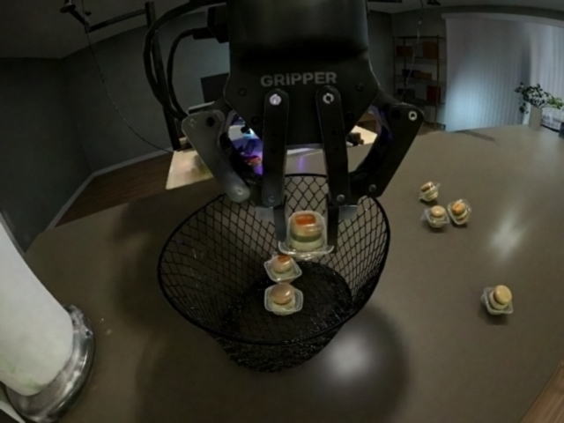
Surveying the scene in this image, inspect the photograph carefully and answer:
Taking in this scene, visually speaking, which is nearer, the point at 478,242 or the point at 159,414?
the point at 159,414

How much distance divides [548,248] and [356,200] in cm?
40.5

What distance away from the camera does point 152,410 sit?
0.157m

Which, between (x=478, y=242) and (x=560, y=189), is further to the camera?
(x=560, y=189)

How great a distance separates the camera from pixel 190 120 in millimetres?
126

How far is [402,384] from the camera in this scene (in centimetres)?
16.3

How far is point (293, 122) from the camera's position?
0.126 m

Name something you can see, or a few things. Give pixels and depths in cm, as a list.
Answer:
- wrapped snack (313, 237): 15.8 cm
- packaged snack (284, 301): 22.9 cm
- potted plant (527, 98): 85.2 cm
- black mesh basket (224, 337): 11.6 cm

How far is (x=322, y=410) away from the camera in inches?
6.22

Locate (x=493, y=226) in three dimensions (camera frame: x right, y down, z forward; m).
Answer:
(0.348, 0.024, 0.310)

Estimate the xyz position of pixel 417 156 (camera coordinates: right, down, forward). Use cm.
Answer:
(34.5, -14.0, 56.5)

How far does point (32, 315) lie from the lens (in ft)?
0.461

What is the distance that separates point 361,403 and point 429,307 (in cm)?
12.8

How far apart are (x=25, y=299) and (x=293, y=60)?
29.9 cm

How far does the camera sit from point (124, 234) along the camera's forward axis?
1.332 feet

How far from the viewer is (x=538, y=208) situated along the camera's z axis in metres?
0.322

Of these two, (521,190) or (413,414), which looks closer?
(413,414)

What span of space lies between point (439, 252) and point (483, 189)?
0.261m
